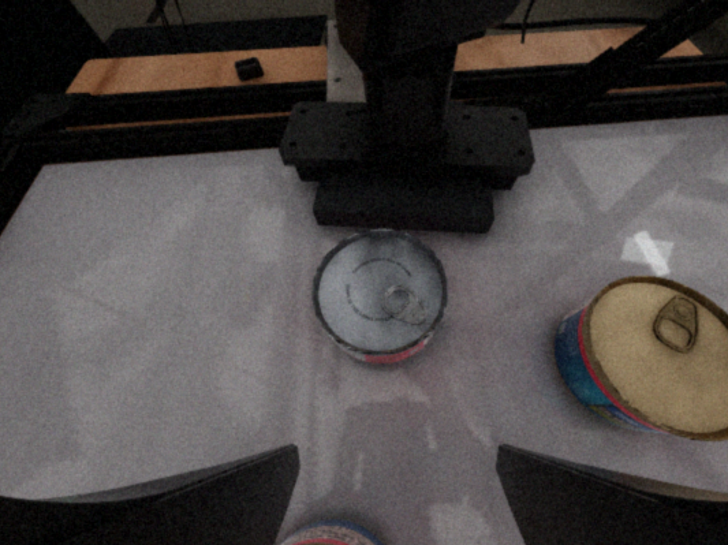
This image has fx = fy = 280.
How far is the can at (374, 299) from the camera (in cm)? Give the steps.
Physical span ≈ 8.5 cm
Edge pixels: (334, 340), (428, 245)
Span in the image = √((428 − 334)² + (340 − 245)²) = 134 px
Distance from the camera = focal length × physical span ÷ span in the image = 280 × 8.5 ÷ 134 = 17.8 cm
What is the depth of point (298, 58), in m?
0.35
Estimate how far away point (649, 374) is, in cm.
14.6
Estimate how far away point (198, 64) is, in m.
0.35
